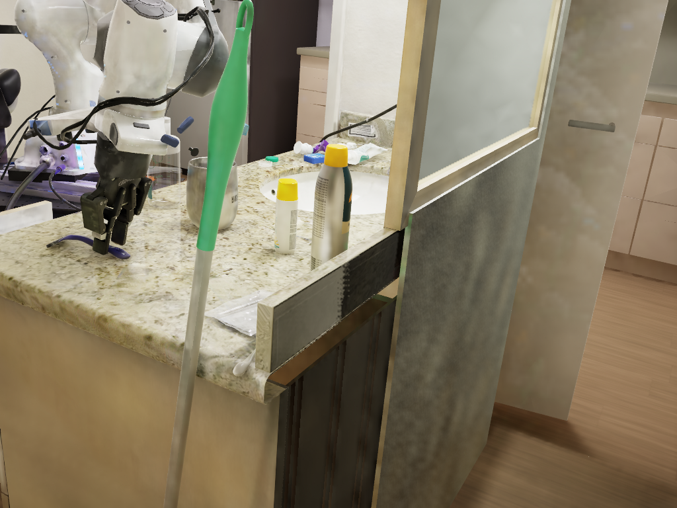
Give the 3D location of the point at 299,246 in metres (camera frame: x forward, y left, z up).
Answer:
(1.091, 0.063, 0.012)

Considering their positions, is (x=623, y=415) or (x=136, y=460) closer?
(x=136, y=460)

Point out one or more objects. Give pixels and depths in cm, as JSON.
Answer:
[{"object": "grey spray can", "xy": [331, 190], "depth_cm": 90.4}, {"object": "stick", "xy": [229, 102], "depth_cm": 60.9}, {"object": "white tube", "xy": [369, 152], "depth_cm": 167.4}, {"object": "white bottle", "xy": [286, 215], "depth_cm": 102.8}]

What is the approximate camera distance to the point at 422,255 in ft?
3.461

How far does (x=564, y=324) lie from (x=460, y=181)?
1.056 metres

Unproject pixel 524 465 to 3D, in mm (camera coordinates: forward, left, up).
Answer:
(1924, -534, -608)

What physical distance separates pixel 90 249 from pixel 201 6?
40.3 cm

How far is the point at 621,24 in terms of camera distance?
173.0 cm

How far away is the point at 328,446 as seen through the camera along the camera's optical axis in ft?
3.075

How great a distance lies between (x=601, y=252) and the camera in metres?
1.927

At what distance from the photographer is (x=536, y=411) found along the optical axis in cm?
215.7

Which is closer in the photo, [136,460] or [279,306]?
[279,306]

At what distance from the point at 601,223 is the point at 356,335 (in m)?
1.240

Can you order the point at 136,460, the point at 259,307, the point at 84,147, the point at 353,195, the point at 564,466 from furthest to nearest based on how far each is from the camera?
1. the point at 564,466
2. the point at 353,195
3. the point at 84,147
4. the point at 136,460
5. the point at 259,307

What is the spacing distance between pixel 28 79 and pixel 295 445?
2214mm

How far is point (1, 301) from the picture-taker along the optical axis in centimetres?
97.3

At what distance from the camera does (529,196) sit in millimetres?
1676

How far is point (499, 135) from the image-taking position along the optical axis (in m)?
1.346
